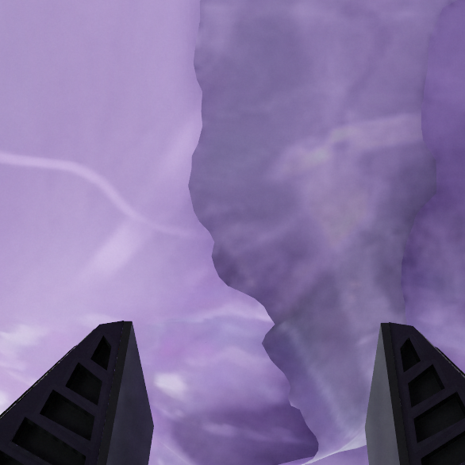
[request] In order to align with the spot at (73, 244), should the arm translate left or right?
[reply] Left
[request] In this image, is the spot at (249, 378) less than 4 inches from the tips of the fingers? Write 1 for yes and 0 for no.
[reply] 1
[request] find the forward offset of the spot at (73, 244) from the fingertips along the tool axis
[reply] 0.03 meters
